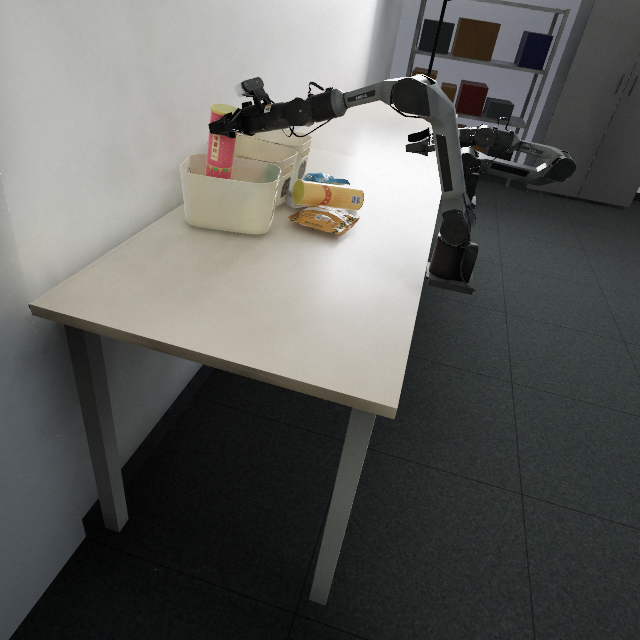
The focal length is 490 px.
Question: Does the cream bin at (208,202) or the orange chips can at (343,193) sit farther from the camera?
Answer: The orange chips can

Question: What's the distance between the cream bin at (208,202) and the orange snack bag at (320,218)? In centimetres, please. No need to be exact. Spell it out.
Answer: Thirty centimetres

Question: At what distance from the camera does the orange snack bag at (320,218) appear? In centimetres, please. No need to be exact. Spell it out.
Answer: One hundred thirty-two centimetres

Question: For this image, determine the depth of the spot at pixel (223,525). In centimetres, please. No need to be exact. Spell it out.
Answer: One hundred forty centimetres

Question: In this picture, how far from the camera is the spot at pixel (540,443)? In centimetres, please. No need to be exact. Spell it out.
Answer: One hundred eighty-four centimetres

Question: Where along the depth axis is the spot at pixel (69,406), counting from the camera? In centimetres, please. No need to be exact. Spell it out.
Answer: One hundred eleven centimetres

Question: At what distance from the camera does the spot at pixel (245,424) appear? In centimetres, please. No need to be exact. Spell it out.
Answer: One hundred seventy-three centimetres

